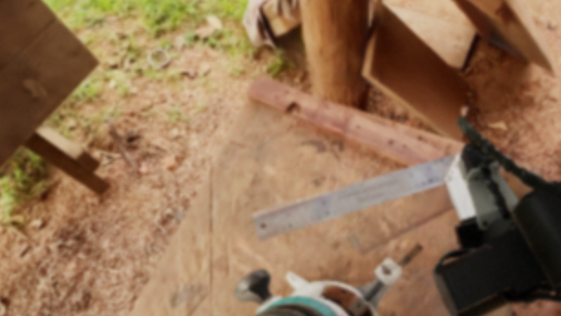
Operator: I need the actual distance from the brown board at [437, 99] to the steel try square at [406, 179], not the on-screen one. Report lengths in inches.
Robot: 38.0 inches
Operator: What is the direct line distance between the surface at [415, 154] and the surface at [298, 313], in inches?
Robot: 13.9 inches
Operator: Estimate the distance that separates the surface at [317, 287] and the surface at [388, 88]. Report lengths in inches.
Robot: 34.0 inches
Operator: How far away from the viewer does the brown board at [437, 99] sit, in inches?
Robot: 59.0 inches
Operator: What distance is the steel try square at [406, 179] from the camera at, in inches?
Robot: 24.6 inches
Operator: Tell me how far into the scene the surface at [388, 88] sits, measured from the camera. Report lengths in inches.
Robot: 53.9 inches
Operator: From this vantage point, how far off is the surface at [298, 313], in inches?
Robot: 18.8 inches
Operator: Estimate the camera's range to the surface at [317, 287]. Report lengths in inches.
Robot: 25.2 inches
